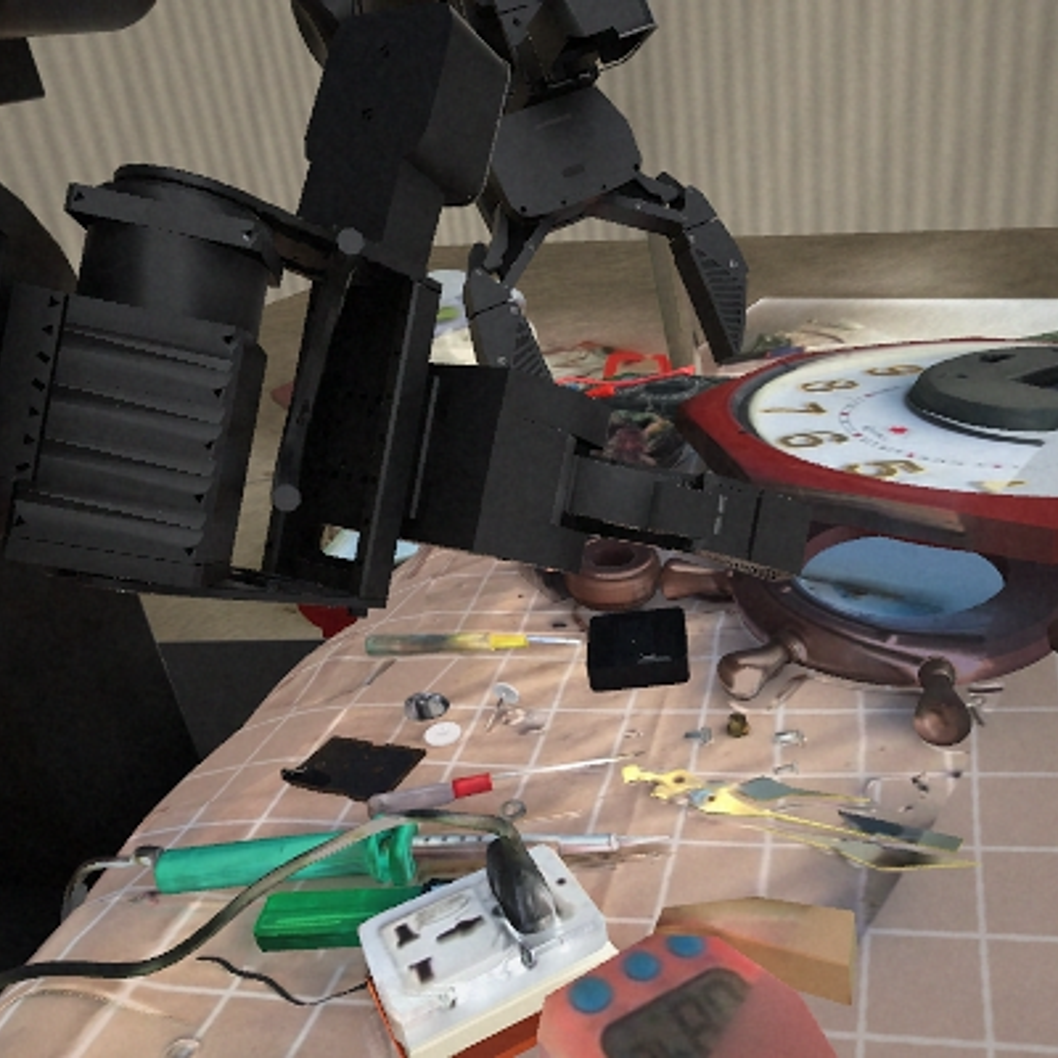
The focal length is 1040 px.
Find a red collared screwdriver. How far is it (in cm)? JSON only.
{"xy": [458, 786], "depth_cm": 49.5}
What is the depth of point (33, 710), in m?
0.722
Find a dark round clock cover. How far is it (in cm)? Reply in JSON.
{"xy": [1022, 392], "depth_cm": 71.2}
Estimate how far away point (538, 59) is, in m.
0.515
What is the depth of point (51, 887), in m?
0.792
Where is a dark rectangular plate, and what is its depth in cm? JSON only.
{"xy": [358, 773], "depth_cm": 52.6}
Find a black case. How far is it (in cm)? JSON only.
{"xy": [612, 678], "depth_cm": 56.8}
